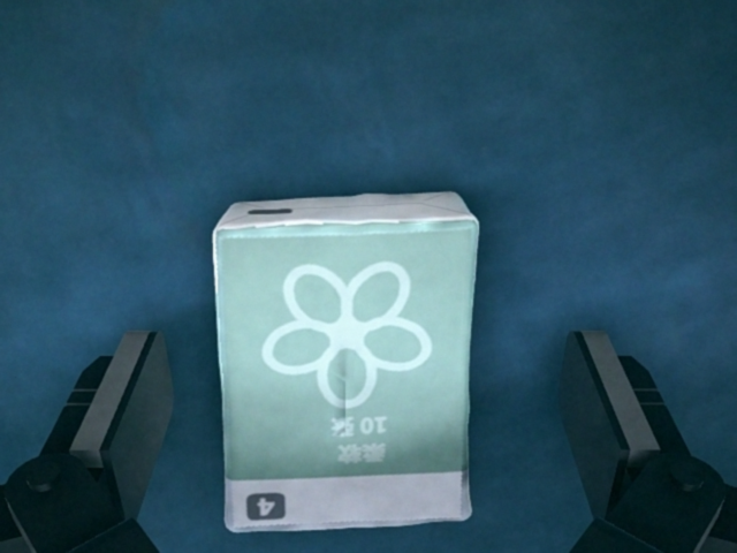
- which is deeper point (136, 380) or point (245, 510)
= point (245, 510)
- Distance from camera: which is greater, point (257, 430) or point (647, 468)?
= point (257, 430)
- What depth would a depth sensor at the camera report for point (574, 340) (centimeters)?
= 15.4
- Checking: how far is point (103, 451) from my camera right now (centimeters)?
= 12.5
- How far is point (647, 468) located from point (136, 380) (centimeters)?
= 9.1
